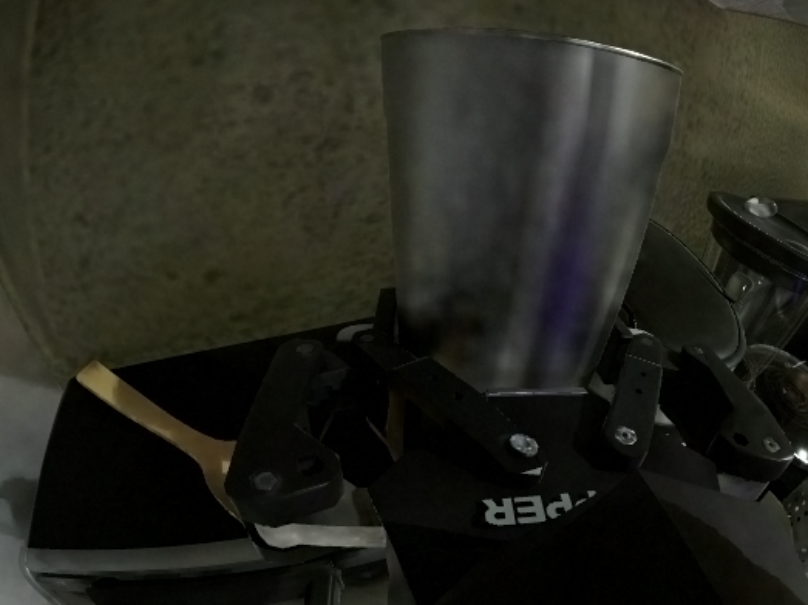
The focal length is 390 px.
Which direction, left or right, aligns the end effector with the wooden utensil at 107,391?
Options: left | right
Answer:
left
Along the gripper's pointing direction, would the wooden utensil at 107,391 lie beyond a 9.1 cm advance?
Options: No | Yes
Answer:
No
How big a vertical shift, in the gripper's frame, aims the gripper at the wooden utensil at 107,391?
Options: up by 10.3 cm | down by 10.3 cm
Answer:
down by 10.3 cm
